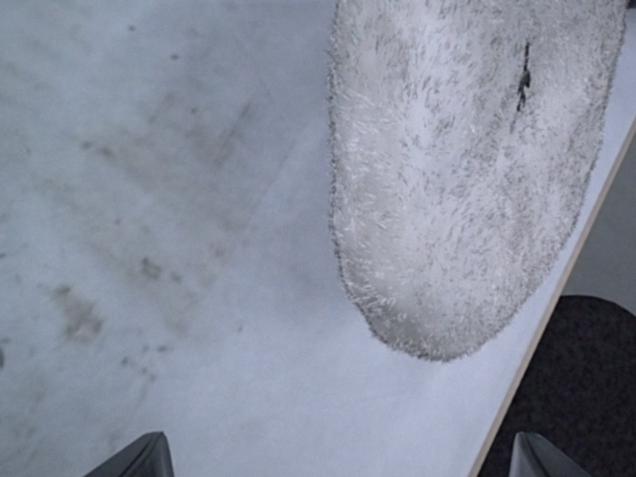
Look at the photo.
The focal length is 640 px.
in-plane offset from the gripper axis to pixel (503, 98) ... Right by 3.6 cm, then up by 4.5 cm.
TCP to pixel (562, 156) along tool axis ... 9.7 cm.
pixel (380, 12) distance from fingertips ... 8.0 cm.
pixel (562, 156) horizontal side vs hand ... Right.
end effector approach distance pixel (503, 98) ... 6.7 cm.
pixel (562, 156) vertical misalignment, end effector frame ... Up by 2.3 cm.
